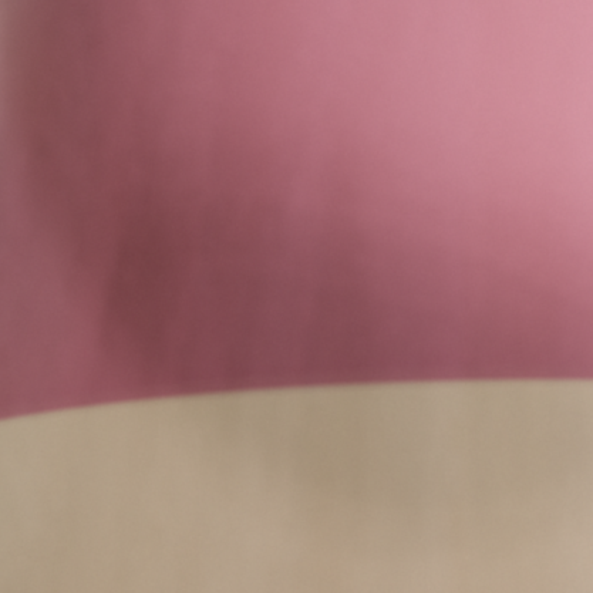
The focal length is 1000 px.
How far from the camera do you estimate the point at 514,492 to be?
0.04 m

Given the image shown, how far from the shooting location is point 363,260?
4.1 centimetres

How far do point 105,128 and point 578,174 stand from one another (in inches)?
0.85

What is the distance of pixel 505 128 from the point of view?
43 mm

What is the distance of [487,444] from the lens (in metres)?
0.04

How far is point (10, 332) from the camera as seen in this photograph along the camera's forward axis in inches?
1.89

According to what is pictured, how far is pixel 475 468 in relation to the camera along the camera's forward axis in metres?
0.04

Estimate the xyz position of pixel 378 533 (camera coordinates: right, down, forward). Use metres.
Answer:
(0.003, 0.009, 0.037)

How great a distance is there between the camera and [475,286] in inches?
1.59

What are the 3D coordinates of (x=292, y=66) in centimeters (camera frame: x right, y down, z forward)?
(0.0, -1.0, 4.5)

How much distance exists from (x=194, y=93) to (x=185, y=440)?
0.052 feet

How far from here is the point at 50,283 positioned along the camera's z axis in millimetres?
47

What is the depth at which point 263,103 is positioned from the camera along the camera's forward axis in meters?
0.04

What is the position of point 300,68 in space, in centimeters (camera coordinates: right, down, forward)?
(0.0, -1.0, 4.5)
